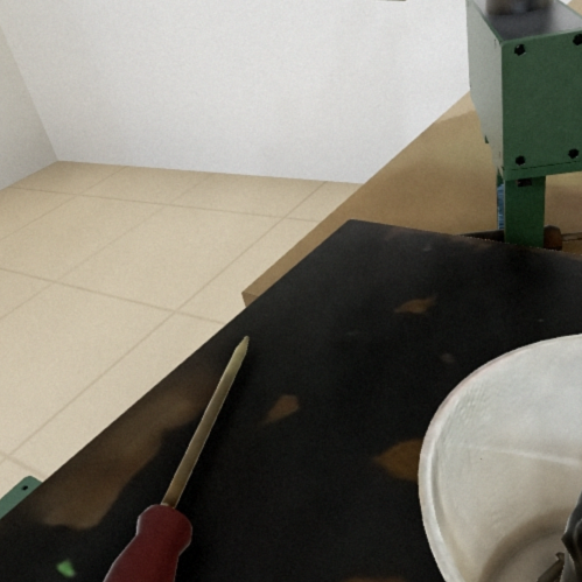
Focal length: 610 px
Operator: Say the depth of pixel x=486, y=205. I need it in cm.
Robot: 50.2 cm
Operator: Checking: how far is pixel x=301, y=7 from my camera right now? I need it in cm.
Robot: 204.6 cm
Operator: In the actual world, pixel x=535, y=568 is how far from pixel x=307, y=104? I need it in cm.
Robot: 219.5 cm
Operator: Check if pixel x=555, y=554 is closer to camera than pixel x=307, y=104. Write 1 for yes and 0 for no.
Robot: 1
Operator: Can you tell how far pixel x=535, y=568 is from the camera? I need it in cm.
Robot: 20.6 cm
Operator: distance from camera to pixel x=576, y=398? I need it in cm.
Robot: 19.2 cm
